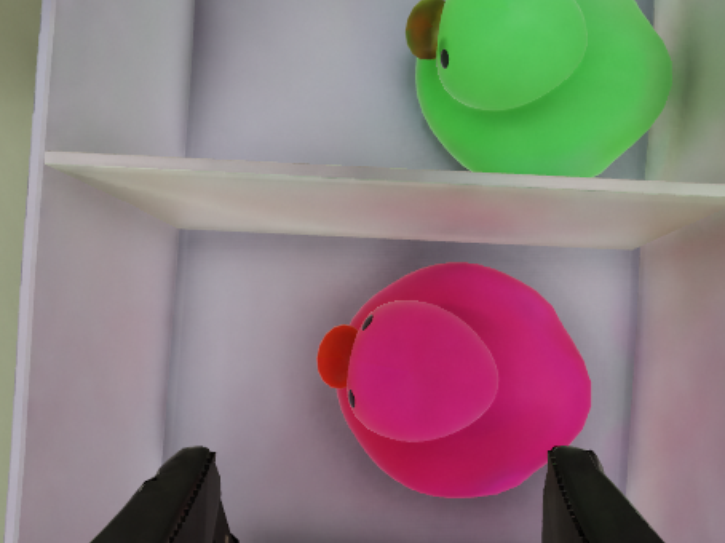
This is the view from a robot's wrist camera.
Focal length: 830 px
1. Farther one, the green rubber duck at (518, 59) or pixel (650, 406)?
pixel (650, 406)
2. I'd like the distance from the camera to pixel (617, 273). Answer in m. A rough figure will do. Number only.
0.19
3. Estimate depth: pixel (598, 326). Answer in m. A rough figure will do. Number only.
0.19
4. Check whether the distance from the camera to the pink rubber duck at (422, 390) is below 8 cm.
No
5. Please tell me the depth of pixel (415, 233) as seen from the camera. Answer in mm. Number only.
181
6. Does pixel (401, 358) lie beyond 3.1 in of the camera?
Yes
